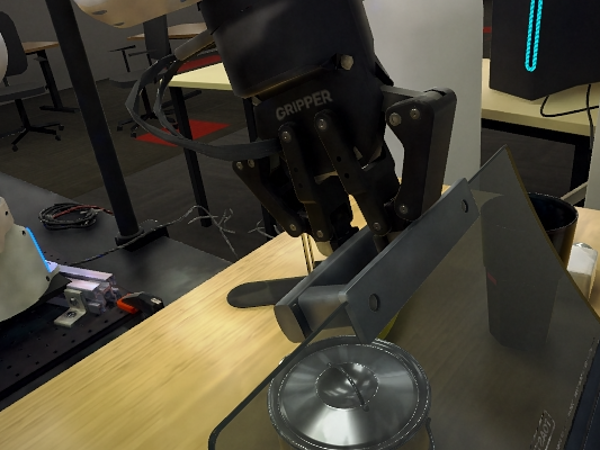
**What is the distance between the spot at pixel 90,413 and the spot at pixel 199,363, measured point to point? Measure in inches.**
4.2

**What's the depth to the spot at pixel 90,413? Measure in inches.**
18.6

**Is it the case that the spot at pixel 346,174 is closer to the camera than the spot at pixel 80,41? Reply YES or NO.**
YES

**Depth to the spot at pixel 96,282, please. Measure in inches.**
30.6

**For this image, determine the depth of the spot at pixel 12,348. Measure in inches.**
28.1

